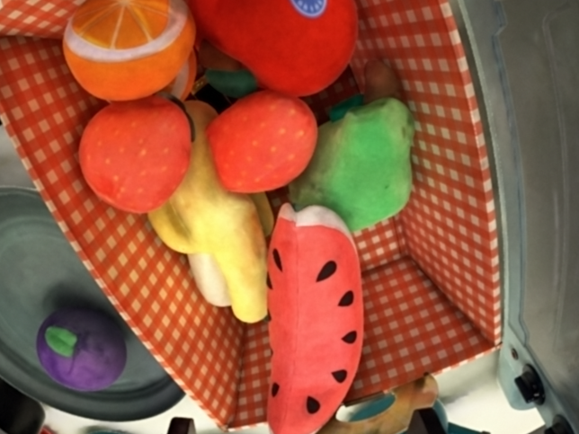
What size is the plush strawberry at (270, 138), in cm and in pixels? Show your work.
Actual size ≈ 5.0 cm
Opposite edges: (212, 156), (316, 125)
Apparent size = √((316 - 212)² + (156 - 125)²) = 109 px
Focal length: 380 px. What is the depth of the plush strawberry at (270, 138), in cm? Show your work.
Distance from the camera = focal length · actual size / apparent size = 380 · 5.0 / 109 = 17.4 cm
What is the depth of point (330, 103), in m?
0.223
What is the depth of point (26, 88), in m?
0.145
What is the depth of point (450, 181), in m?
0.167
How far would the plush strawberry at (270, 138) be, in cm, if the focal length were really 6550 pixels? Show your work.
Distance from the camera = focal length · actual size / apparent size = 6550 · 5.0 / 109 = 300.5 cm
